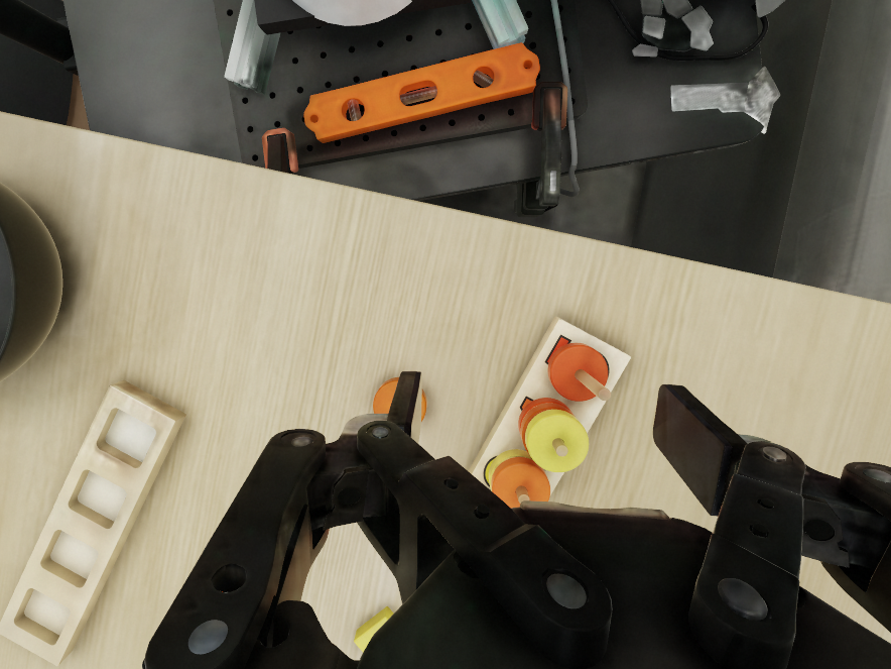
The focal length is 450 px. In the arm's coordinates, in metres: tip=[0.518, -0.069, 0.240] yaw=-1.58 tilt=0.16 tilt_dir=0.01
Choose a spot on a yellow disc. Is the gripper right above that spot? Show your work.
Yellow disc: at (545, 425)
Where the gripper would land: (493, 323)
Offset right in the picture ≈ 0.029 m
Offset up in the picture ≈ -0.053 m
Picture right, in the arm's axes = (cos(yaw), sin(yaw)) = (cos(-1.58), sin(-1.58)) = (-0.009, -1.000)
Picture up, in the arm's axes = (-sin(yaw), cos(yaw)) = (1.000, -0.009)
Move = offset right * picture right + offset up * picture up = 0.029 * (-0.009, -1.000) + (-0.053) * (1.000, -0.009) = (-0.053, -0.029) m
Goal = tip + move = (0.518, -0.069) + (-0.053, -0.029) = (0.465, -0.098) m
Distance to move = sqrt((-0.053)^2 + (-0.029)^2) = 0.060 m
Lined up (within 0.02 m)? 0.060 >= 0.02, so no
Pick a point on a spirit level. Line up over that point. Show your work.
Spirit level: at (501, 65)
Where the gripper would land: (493, 323)
Offset right in the picture ≈ 0.005 m
Offset up in the picture ≈ 0.200 m
Picture right, in the arm's axes = (cos(yaw), sin(yaw)) = (cos(-1.58), sin(-1.58)) = (-0.009, -1.000)
Picture up, in the arm's axes = (-sin(yaw), cos(yaw)) = (1.000, -0.009)
Move = offset right * picture right + offset up * picture up = 0.005 * (-0.009, -1.000) + 0.200 * (1.000, -0.009) = (0.200, -0.007) m
Goal = tip + move = (0.518, -0.069) + (0.200, -0.007) = (0.718, -0.076) m
Distance to move = sqrt(0.200^2 + (-0.007)^2) = 0.200 m
Already lined up (within 0.02 m)? 0.200 >= 0.02, so no
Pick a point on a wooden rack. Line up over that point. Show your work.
Wooden rack: at (110, 463)
Where the gripper would land: (493, 323)
Offset right in the picture ≈ -0.268 m
Offset up in the picture ≈ -0.108 m
Picture right, in the arm's axes = (cos(yaw), sin(yaw)) = (cos(-1.58), sin(-1.58)) = (-0.009, -1.000)
Picture up, in the arm's axes = (-sin(yaw), cos(yaw)) = (1.000, -0.009)
Move = offset right * picture right + offset up * picture up = -0.268 * (-0.009, -1.000) + (-0.108) * (1.000, -0.009) = (-0.106, 0.269) m
Goal = tip + move = (0.518, -0.069) + (-0.106, 0.269) = (0.412, 0.200) m
Distance to move = sqrt((-0.106)^2 + 0.269^2) = 0.289 m
Already lined up (within 0.02 m)? 0.289 >= 0.02, so no
